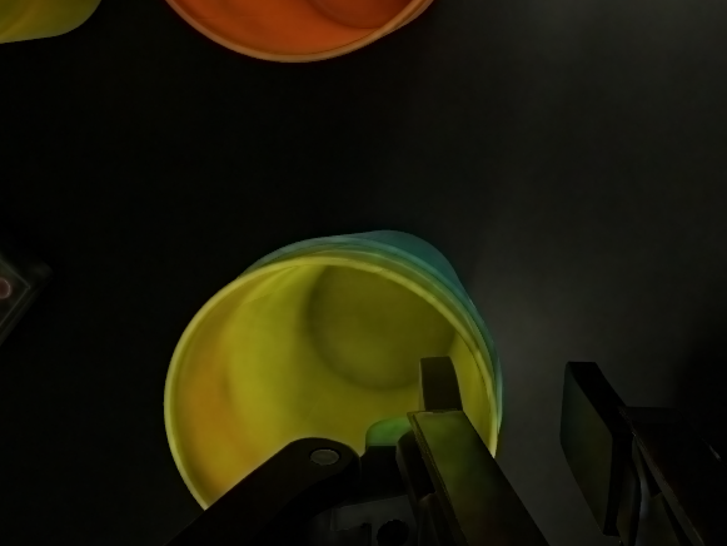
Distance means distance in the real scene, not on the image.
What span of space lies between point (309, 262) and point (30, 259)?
165 millimetres

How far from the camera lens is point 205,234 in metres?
0.272

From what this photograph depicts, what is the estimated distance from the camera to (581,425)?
0.502ft

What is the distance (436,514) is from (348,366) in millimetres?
156

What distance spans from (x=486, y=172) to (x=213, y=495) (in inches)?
5.46

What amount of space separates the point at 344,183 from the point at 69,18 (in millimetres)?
108

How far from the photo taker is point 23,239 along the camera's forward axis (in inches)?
11.19

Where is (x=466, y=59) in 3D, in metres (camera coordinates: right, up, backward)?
(0.035, 0.072, -0.243)

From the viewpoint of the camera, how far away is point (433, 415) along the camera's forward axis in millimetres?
126

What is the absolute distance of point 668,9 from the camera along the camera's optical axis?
0.229 m

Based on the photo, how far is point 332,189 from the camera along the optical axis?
260mm

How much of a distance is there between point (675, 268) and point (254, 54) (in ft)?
0.532

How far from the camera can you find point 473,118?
247 millimetres

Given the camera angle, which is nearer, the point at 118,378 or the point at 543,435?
the point at 543,435

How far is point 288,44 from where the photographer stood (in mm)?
183

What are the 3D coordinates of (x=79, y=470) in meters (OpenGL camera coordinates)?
(-0.117, -0.081, -0.304)

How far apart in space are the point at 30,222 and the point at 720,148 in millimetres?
251

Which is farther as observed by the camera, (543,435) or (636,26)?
(543,435)

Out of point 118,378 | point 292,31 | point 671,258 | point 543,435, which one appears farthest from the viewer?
point 118,378

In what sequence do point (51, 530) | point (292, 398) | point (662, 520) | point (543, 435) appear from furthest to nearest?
point (51, 530) > point (543, 435) > point (292, 398) > point (662, 520)

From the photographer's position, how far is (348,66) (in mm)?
250

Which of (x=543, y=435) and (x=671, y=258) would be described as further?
(x=543, y=435)

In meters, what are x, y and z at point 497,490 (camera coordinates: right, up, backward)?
(0.018, -0.029, -0.097)
